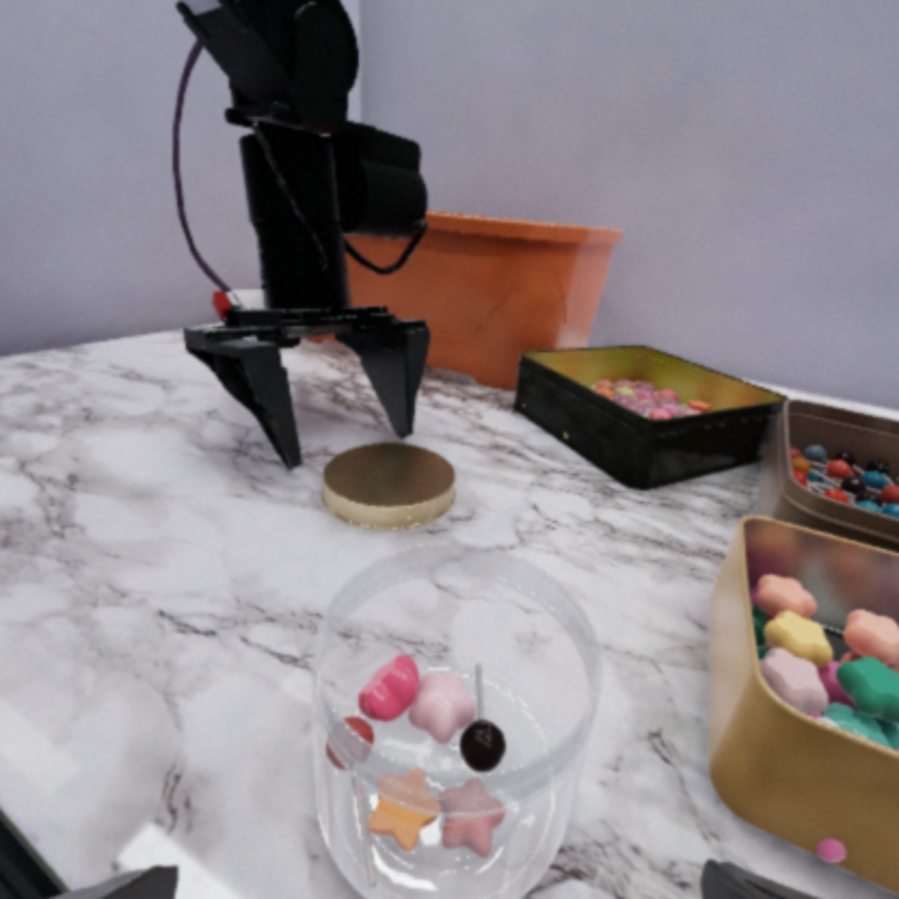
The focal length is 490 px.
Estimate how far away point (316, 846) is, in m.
0.14
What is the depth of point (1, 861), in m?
0.13
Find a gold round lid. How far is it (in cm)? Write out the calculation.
Position in the image: (368, 487)
Edges: (321, 487), (453, 487)
Span in pixels = 453 − 321 = 132 px
True span ≈ 7.8 cm
Depth = focal length × true span / span in pixels = 490 × 7.8 / 132 = 29.0 cm
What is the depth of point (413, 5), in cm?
74.0
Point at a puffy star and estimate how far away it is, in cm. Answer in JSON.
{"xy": [809, 647], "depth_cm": 18.9}
